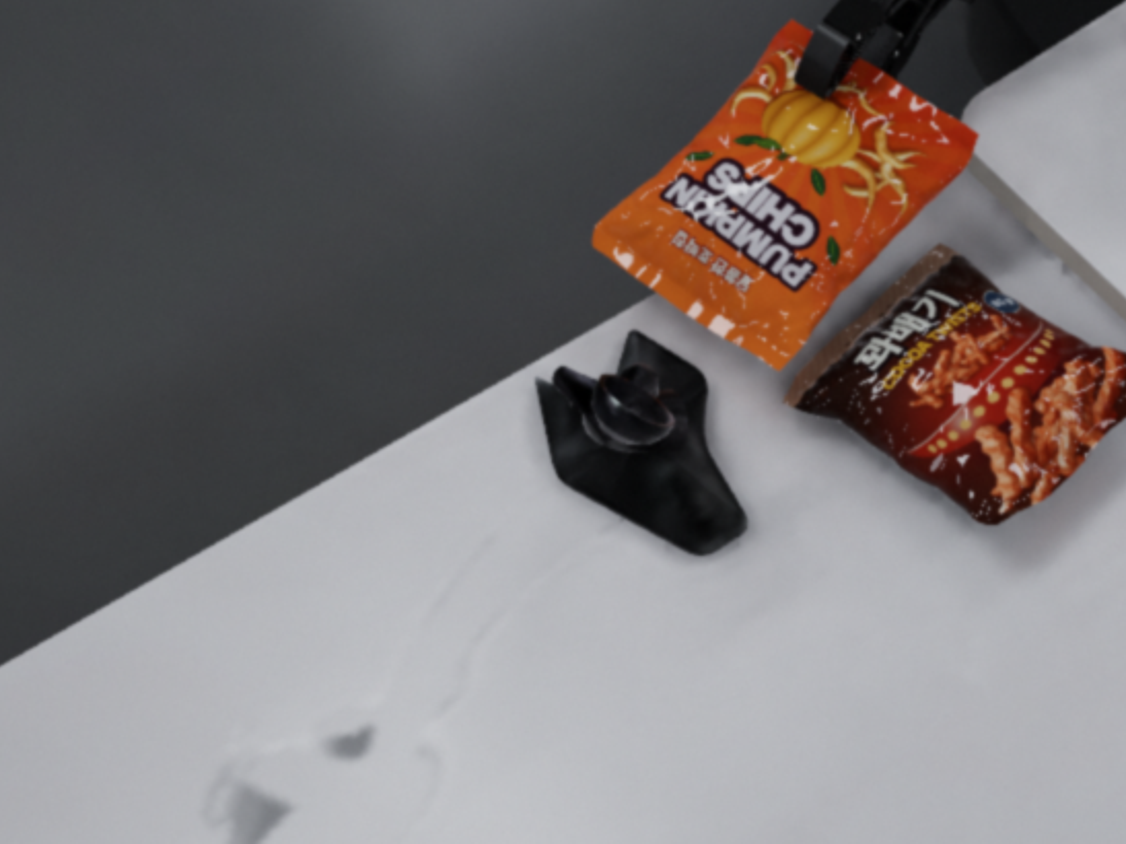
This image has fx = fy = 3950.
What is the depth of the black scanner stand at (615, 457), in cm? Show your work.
Physical size ≈ 10.0 cm
Opposite edges: (558, 475), (705, 431)
Size in pixels = sqrt((705 - 558)^2 + (475 - 431)^2) = 153 px
Depth = focal length * physical size / size in pixels = 3950 * 10.0 / 153 = 258.2 cm
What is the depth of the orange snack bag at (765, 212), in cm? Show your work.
Physical size ≈ 21.4 cm
Opposite edges: (678, 308), (889, 76)
Size in pixels = sqrt((889 - 678)^2 + (308 - 76)^2) = 314 px
Depth = focal length * physical size / size in pixels = 3950 * 21.4 / 314 = 269.2 cm
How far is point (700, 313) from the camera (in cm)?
259.2
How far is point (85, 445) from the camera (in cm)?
346.2
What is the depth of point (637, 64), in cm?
372.5
